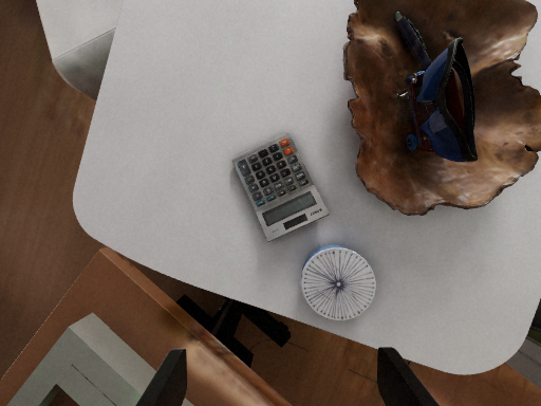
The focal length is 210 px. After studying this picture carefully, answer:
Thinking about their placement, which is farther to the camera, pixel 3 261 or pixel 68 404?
pixel 3 261

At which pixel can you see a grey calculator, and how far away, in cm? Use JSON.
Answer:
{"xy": [276, 171], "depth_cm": 31.1}

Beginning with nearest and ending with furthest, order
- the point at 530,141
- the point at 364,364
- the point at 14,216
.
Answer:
the point at 530,141 → the point at 364,364 → the point at 14,216

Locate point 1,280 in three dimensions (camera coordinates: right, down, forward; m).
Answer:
(-1.562, 0.451, 1.191)

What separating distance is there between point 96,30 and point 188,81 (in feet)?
1.358

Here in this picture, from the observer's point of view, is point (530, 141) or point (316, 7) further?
point (316, 7)

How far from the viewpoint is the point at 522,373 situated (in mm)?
682

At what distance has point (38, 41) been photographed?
3.759 ft

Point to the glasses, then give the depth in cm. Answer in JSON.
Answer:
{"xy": [451, 143], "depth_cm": 22.6}

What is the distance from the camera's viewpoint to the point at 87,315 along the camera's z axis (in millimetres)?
337

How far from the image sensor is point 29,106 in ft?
3.798

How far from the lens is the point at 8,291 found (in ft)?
3.901

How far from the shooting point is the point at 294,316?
32.8cm

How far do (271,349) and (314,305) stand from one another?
1008mm

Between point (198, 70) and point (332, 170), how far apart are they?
27.0cm

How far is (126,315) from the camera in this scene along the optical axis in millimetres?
331

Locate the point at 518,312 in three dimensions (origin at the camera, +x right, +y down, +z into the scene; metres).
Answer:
(0.366, 0.161, 0.303)

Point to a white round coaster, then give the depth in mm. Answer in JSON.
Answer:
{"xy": [331, 288], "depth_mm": 288}

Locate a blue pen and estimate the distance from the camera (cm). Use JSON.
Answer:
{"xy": [416, 50], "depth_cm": 27.6}

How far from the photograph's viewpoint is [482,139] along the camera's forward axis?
0.273m
